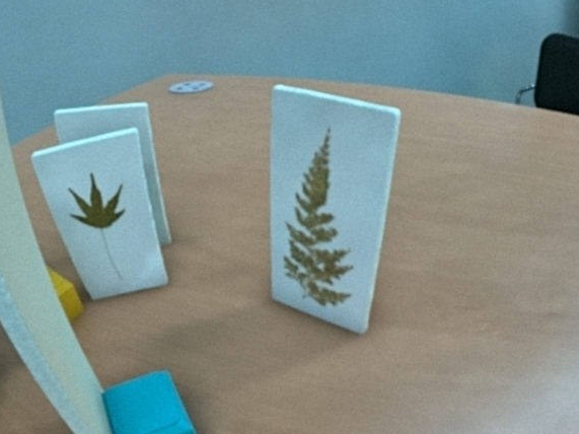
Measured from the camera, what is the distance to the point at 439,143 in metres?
0.43

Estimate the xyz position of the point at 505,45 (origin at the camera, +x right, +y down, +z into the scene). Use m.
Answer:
(0.760, -0.622, 1.216)

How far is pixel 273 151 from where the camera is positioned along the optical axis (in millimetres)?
182

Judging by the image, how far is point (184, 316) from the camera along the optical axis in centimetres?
21.3

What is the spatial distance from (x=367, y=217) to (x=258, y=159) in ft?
0.78

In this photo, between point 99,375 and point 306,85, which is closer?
point 99,375

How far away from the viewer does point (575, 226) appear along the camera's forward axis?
274 millimetres

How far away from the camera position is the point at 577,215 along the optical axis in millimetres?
289

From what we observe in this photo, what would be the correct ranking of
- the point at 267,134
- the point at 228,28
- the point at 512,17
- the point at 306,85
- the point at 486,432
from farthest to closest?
the point at 512,17 > the point at 228,28 > the point at 306,85 > the point at 267,134 > the point at 486,432

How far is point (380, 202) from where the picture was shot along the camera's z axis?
0.532 feet

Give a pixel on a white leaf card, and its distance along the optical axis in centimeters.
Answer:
(111,226), 20.9 centimeters

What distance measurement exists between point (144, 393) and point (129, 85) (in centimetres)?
85.2

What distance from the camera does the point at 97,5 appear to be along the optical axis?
2.396ft

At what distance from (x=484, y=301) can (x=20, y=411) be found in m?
0.26

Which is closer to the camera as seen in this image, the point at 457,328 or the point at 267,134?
the point at 457,328

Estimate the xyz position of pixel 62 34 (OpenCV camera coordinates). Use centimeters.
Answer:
(-50.7, -38.0, 72.9)

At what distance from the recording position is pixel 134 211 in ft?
0.69

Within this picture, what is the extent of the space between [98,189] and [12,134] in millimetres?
814
